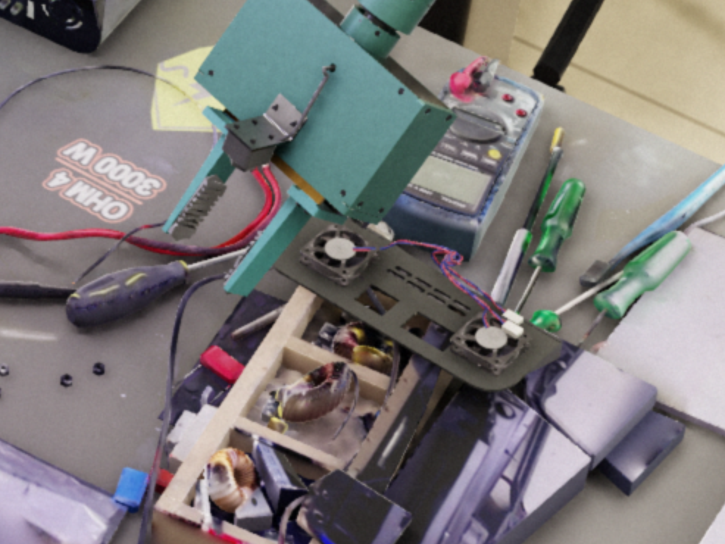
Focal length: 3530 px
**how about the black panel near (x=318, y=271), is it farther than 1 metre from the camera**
Yes

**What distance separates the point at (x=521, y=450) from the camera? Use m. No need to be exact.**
The camera is 2.3 metres from the point at (x=521, y=450).

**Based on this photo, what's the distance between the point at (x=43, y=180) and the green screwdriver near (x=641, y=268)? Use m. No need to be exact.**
Estimated: 0.4 metres.

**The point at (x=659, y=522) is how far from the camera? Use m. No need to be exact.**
Around 2.4 metres.

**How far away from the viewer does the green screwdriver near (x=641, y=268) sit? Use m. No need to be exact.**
Depth: 2.5 metres.

